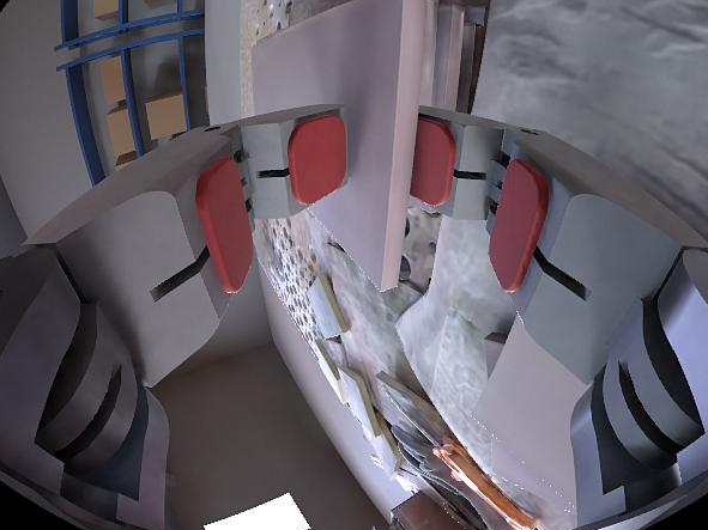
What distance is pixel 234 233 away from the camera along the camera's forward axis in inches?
2.69

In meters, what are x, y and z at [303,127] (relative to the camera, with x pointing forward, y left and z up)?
(0.091, 0.017, 0.045)

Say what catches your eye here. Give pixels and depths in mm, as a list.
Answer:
- grey rectangular slab (319, 293): 510 mm

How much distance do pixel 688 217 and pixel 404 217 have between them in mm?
113

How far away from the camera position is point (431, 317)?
0.735ft

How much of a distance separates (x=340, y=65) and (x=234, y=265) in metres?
0.10

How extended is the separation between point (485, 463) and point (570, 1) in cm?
29.7

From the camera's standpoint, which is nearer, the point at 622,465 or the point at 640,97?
the point at 622,465

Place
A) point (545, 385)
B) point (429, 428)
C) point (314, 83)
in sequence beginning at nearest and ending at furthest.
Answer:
point (545, 385)
point (314, 83)
point (429, 428)

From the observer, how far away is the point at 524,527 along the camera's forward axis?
15.3 centimetres

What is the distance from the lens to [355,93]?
10.9 centimetres

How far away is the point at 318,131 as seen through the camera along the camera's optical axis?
9.8 centimetres

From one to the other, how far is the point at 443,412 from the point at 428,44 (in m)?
0.27

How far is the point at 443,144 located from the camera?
9.1cm

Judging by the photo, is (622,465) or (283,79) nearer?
(622,465)

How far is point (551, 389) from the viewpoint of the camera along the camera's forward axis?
4.39 inches

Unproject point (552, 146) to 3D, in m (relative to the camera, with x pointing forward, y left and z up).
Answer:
(0.065, -0.052, 0.032)

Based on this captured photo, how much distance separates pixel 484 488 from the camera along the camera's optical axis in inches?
8.10
